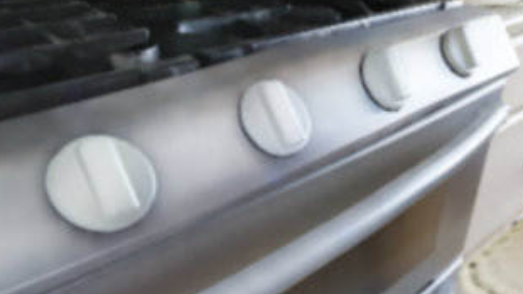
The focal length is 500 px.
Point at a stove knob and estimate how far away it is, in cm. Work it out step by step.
Pixel: (105, 168)
Edge pixels: (78, 227), (122, 140)
Size in pixels = sqrt((122 - 78)^2 + (227 - 140)^2) = 97 px
Real size: about 5.6 cm
Depth = focal length * real size / size in pixels = 500 * 5.6 / 97 = 28.9 cm
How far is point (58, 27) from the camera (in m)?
0.42
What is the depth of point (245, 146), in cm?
34.7
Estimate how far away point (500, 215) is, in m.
1.02
